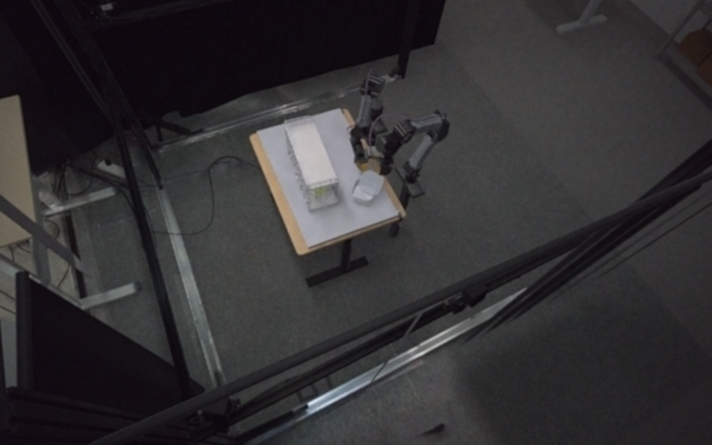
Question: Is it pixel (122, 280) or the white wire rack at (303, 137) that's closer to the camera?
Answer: the white wire rack at (303, 137)

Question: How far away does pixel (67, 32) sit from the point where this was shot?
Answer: 2.23 metres

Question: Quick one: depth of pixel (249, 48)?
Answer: 2.79 metres

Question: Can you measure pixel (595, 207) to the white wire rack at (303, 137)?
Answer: 2.22 metres

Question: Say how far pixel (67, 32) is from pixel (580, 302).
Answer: 3.31 metres

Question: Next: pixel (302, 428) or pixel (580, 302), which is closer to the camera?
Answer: pixel (302, 428)

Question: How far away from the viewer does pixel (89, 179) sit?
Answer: 2.92 metres

